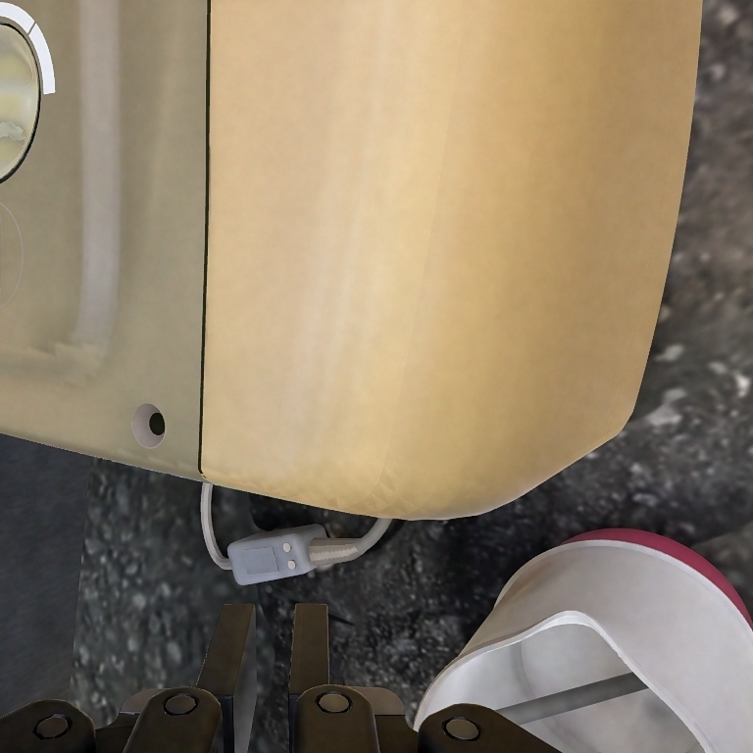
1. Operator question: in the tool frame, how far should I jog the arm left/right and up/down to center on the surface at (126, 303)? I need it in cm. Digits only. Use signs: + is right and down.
[-5.1, -7.3]
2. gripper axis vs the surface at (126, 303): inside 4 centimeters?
no
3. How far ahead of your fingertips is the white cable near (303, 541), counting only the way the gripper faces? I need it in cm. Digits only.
39.5
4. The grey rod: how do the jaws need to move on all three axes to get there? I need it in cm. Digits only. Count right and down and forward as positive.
[+17.4, +13.5, +23.2]
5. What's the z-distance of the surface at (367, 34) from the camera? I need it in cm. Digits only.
18.4
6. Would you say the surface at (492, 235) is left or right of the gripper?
right
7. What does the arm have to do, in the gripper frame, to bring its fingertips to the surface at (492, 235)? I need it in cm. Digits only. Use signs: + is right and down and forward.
[+5.5, -9.1, +5.2]
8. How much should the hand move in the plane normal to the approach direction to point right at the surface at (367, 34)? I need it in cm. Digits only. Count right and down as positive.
[+2.0, -14.1]
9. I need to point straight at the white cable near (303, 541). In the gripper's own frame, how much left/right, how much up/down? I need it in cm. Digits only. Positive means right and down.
[-0.5, +11.3]
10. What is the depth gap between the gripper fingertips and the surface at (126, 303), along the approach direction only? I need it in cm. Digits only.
7.6
